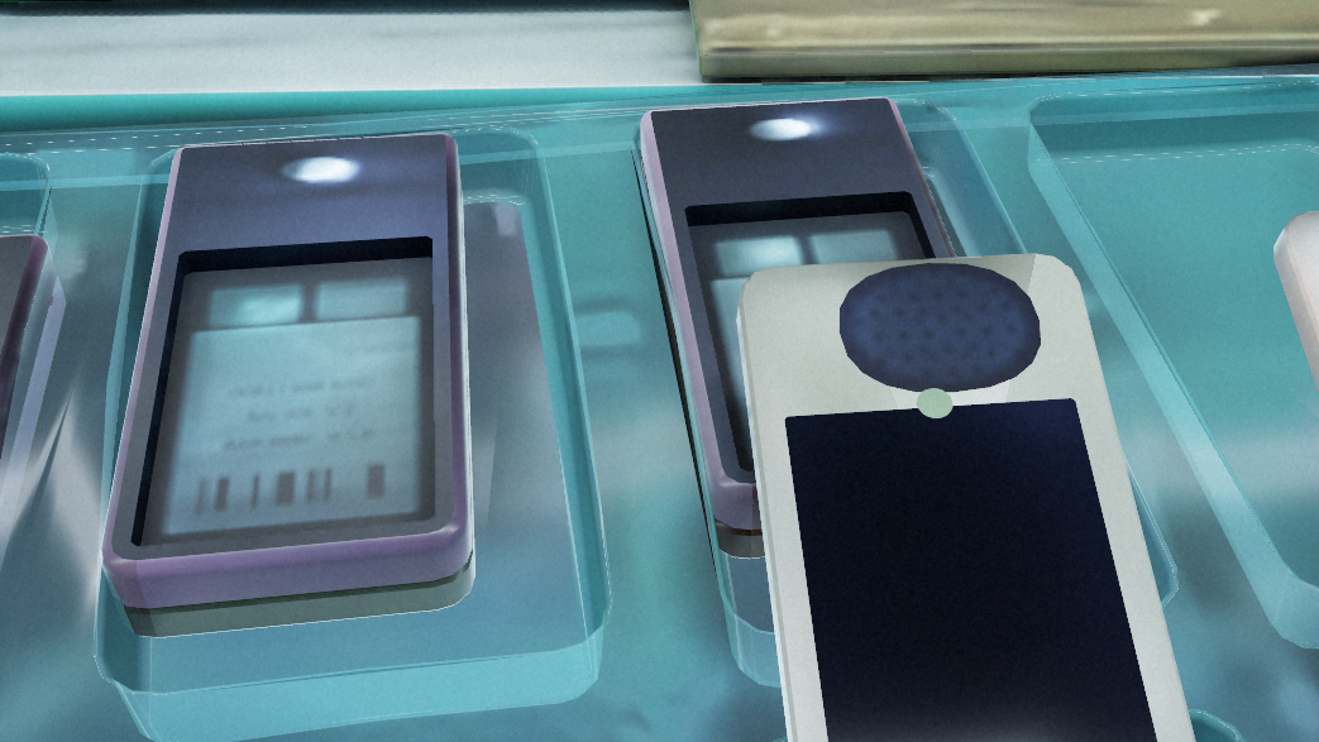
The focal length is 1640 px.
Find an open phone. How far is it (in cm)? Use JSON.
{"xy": [1043, 683], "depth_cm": 21.6}
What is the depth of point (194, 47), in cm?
36.8
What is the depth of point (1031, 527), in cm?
22.8
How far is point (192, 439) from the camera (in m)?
0.260
